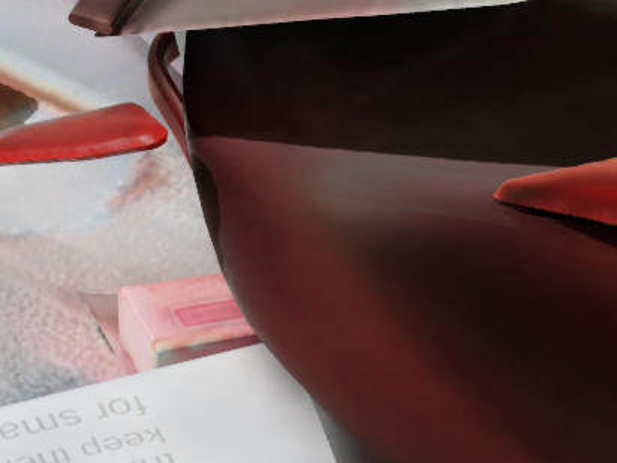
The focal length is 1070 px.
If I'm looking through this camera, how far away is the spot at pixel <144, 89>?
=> 0.266 m
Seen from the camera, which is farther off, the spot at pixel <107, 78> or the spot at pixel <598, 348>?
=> The spot at pixel <107, 78>
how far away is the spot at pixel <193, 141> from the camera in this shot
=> 0.129 m
